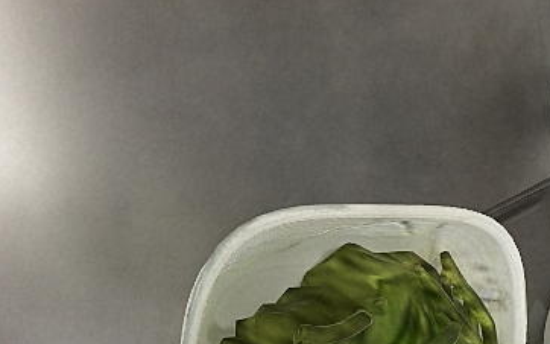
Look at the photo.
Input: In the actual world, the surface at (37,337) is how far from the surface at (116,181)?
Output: About 0.087 meters.
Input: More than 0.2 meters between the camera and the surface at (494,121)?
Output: yes
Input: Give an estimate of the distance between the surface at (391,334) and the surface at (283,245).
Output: That's roughly 0.045 meters.
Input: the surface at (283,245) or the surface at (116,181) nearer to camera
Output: That's the surface at (283,245).
